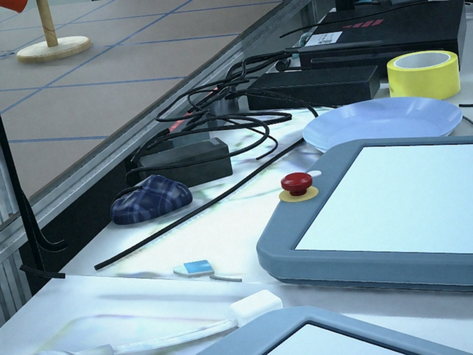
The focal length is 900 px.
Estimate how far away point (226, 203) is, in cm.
104.6
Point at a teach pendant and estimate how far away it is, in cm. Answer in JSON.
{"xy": [388, 233], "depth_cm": 80.8}
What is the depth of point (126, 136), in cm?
114.8
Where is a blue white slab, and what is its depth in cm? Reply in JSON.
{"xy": [204, 267], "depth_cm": 89.0}
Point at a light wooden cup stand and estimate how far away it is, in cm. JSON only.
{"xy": [71, 48], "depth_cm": 157.6}
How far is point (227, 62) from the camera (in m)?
1.482
